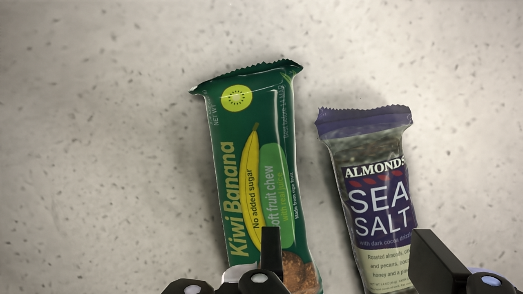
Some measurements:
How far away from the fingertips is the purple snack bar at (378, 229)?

43 mm

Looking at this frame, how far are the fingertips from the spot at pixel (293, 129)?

61 mm

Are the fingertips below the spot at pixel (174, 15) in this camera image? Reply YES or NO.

YES

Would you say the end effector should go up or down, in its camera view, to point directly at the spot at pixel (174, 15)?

Up

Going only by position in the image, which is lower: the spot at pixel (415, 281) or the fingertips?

The spot at pixel (415, 281)

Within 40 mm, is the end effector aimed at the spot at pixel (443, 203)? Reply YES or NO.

NO

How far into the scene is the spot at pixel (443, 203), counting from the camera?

219 mm

